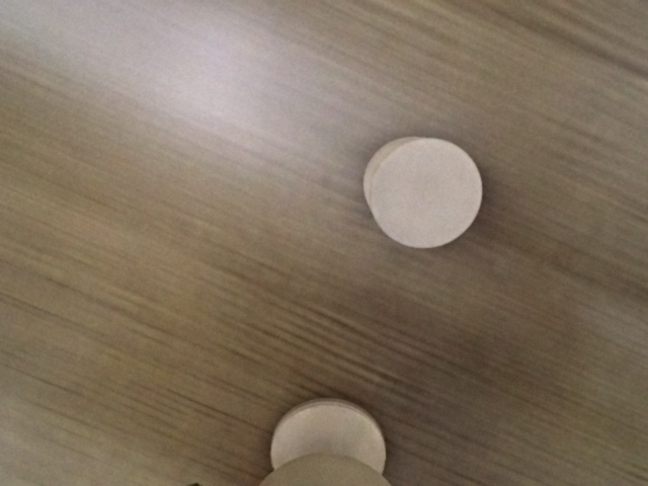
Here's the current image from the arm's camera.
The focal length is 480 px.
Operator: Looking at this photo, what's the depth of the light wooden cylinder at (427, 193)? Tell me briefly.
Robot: 12.3 centimetres or so.
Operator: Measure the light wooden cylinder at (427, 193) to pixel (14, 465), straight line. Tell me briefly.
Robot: About 18.4 centimetres, straight-line.
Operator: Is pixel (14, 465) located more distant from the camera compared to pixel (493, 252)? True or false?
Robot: True
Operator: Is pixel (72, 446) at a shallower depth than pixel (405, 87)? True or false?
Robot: False
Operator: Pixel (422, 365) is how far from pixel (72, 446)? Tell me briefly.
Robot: Somewhere around 13.4 centimetres.
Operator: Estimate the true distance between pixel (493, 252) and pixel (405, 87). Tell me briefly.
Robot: About 6.1 centimetres apart.
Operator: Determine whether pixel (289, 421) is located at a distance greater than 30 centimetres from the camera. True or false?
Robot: False
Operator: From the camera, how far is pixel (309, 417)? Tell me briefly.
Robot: It's 16.7 centimetres away.
